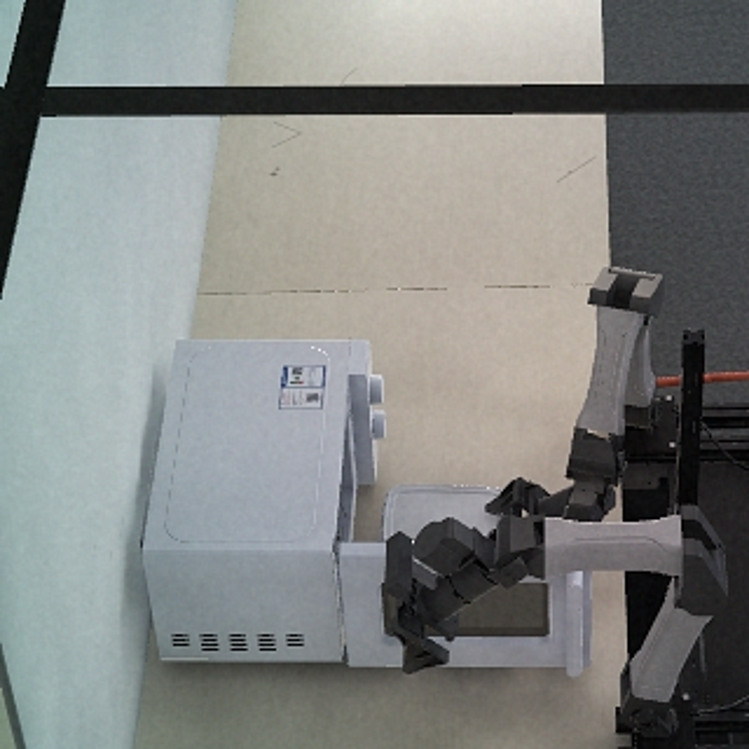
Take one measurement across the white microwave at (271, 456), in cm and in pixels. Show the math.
True span ≈ 48.9 cm
Edges: (271, 339), (271, 662)
Apparent span = 662 − 339 = 323 px
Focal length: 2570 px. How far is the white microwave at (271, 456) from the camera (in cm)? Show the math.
Distance from the camera = focal length × true span ÷ apparent span = 2570 × 48.9 ÷ 323 = 389.1 cm
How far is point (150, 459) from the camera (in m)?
3.816
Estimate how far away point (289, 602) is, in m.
3.635
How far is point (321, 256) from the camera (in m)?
4.388
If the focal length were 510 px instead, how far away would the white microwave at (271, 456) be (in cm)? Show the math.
Distance from the camera = focal length × true span ÷ apparent span = 510 × 48.9 ÷ 323 = 77.2 cm
